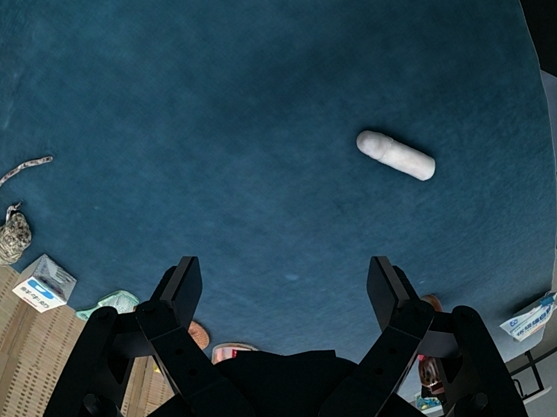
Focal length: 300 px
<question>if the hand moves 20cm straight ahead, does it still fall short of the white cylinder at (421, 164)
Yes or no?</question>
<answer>No</answer>
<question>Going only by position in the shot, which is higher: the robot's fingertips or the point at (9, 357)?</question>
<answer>The robot's fingertips</answer>
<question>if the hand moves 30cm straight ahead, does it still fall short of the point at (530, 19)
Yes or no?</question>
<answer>No</answer>
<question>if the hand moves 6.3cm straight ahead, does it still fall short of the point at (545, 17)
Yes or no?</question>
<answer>Yes</answer>
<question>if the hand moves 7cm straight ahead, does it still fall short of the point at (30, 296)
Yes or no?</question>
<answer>Yes</answer>
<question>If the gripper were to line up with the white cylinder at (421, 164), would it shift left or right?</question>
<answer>Right</answer>
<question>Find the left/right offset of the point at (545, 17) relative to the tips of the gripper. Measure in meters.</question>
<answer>Right by 0.318m</answer>
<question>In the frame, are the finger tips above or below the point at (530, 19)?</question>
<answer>Below</answer>
